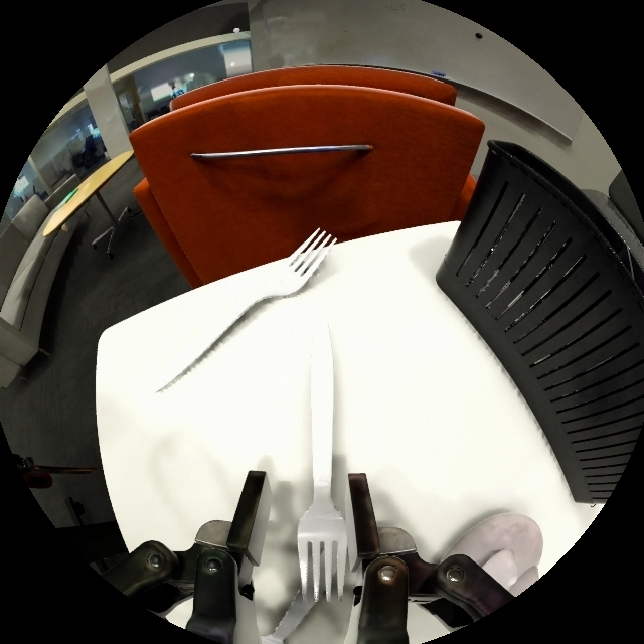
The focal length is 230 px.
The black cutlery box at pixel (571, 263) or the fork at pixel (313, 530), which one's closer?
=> the black cutlery box
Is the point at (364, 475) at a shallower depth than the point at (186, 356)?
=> yes
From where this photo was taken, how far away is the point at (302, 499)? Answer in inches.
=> 3.8 inches
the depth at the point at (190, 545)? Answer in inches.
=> 2.9 inches
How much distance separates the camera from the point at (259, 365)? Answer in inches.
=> 5.2 inches
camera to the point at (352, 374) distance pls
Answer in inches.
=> 5.1 inches
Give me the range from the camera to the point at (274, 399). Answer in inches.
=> 4.8 inches
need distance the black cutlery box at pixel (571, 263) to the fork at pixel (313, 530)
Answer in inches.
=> 7.0 inches
